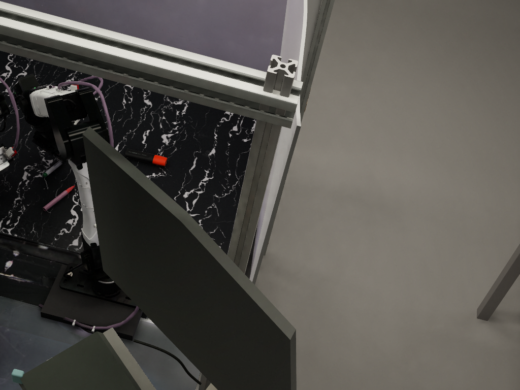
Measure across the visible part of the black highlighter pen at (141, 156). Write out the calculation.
True size ≈ 7.3 cm
Opposite edges: (125, 152), (153, 159)
Apparent size = √((153 − 125)² + (159 − 152)²) = 29 px
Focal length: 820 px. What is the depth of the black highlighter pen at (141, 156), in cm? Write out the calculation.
Distance = focal length × true size / apparent size = 820 × 7.3 / 29 = 206.4 cm
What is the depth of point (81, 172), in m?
1.60
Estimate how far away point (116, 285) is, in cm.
177.5
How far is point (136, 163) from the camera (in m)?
2.09
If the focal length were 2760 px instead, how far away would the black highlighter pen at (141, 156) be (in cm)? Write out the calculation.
Distance = focal length × true size / apparent size = 2760 × 7.3 / 29 = 694.8 cm
